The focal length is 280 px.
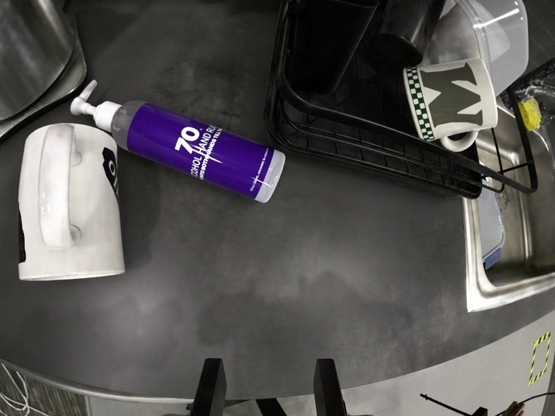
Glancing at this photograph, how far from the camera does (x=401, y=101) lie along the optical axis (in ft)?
1.066

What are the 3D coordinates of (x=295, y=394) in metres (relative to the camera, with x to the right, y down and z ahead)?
(0.018, 0.181, 0.227)

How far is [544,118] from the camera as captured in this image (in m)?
0.484

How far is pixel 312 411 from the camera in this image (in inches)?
39.93

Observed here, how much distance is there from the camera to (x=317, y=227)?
269 mm

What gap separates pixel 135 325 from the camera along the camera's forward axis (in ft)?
0.677

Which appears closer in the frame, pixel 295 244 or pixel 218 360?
pixel 218 360

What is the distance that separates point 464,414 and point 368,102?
594 millimetres

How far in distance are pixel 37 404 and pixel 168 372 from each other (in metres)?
1.326

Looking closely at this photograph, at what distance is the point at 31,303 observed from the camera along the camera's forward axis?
179mm

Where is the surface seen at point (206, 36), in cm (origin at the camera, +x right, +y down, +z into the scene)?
(-8.6, -21.1, 28.8)

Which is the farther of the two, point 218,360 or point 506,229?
point 506,229

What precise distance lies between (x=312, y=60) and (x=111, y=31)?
0.265 meters

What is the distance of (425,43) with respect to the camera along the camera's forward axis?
240 mm

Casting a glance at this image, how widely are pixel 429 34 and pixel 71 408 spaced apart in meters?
1.593

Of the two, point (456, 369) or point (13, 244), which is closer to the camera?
point (13, 244)

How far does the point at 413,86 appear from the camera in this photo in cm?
22.6
